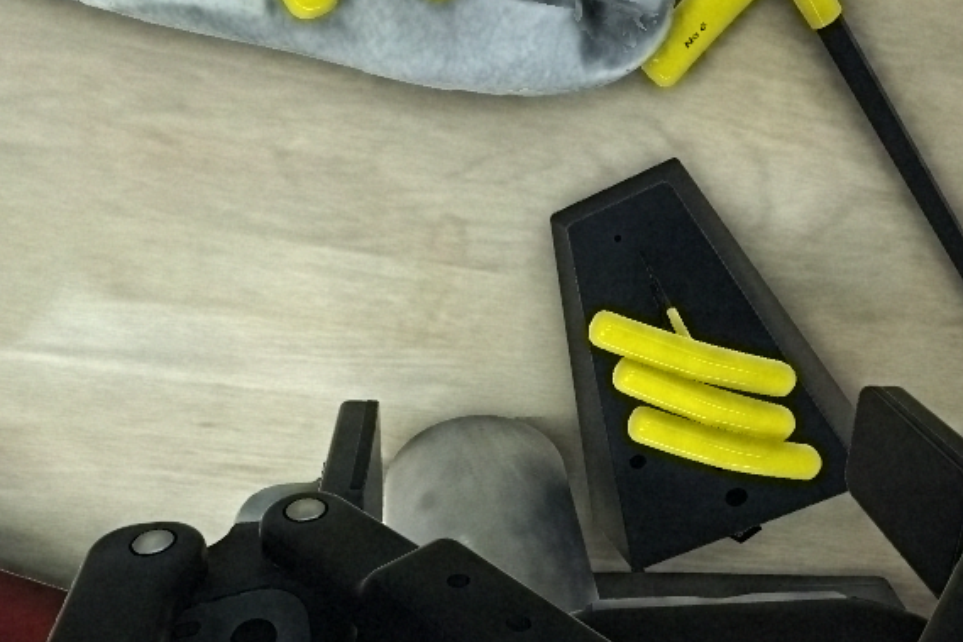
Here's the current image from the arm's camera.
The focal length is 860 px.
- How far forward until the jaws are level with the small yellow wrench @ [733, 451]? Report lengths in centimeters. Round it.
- 12 cm.
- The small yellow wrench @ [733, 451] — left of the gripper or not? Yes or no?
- No.
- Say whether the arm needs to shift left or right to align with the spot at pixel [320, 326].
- Left.
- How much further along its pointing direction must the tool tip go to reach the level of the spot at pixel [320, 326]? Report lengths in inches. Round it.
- 9 in.
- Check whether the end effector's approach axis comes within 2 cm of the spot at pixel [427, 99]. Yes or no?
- No.
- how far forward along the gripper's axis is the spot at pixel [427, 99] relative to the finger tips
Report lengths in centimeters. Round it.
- 22 cm.
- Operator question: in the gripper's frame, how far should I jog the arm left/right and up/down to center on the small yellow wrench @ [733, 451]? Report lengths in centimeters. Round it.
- Right by 8 cm; down by 7 cm.
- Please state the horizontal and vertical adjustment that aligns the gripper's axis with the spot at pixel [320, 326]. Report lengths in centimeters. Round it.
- Left by 9 cm; down by 7 cm.
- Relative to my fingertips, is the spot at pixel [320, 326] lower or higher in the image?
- Higher.
